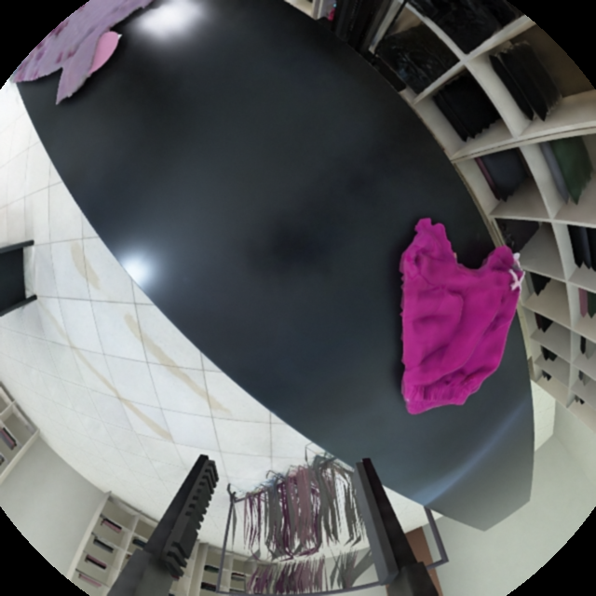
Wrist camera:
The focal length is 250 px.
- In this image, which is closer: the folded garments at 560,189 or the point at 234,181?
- The point at 234,181
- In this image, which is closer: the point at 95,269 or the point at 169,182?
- The point at 169,182
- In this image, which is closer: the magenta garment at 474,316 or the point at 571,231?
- The magenta garment at 474,316
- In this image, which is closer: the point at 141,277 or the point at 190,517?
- The point at 190,517
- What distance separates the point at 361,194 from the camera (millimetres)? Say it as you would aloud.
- Two hundred five millimetres
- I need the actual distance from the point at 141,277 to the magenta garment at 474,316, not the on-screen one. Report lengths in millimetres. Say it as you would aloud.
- Three hundred fifty-eight millimetres
